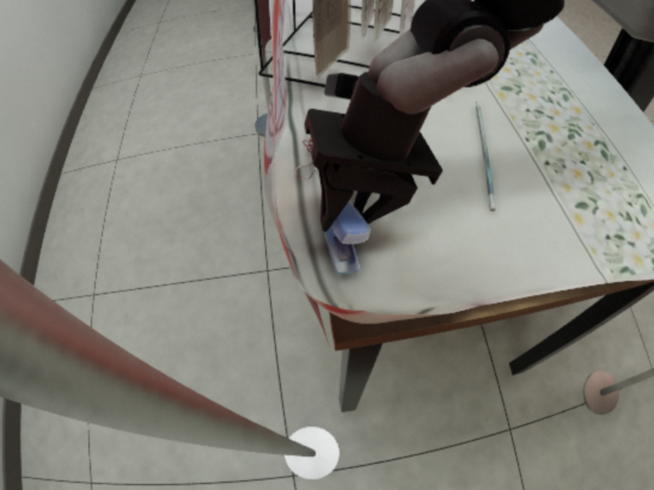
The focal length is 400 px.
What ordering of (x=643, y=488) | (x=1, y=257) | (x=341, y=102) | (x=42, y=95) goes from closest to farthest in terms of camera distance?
(x=341, y=102) → (x=643, y=488) → (x=1, y=257) → (x=42, y=95)

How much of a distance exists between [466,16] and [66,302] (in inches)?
54.93

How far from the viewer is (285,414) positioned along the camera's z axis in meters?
0.99

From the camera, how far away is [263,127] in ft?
4.96

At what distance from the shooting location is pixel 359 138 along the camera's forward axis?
0.28 meters

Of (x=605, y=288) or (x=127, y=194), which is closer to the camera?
(x=605, y=288)

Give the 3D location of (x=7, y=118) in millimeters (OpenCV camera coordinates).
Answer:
(-1156, -464, 1084)

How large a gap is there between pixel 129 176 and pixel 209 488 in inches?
45.05

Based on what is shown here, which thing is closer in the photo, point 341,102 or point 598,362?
point 341,102

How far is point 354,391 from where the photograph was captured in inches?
27.94

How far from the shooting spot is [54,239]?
1.29 metres

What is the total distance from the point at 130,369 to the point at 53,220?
1625 mm

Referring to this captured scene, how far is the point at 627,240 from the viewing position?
375 millimetres

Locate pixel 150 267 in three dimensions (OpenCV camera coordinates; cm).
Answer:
(-57.7, 6.8, 122.1)

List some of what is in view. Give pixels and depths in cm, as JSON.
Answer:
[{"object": "blue stapler", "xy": [347, 222], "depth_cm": 33.1}]

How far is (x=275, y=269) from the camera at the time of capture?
121.2 cm

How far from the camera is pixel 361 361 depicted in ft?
1.66

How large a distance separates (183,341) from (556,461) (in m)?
1.13
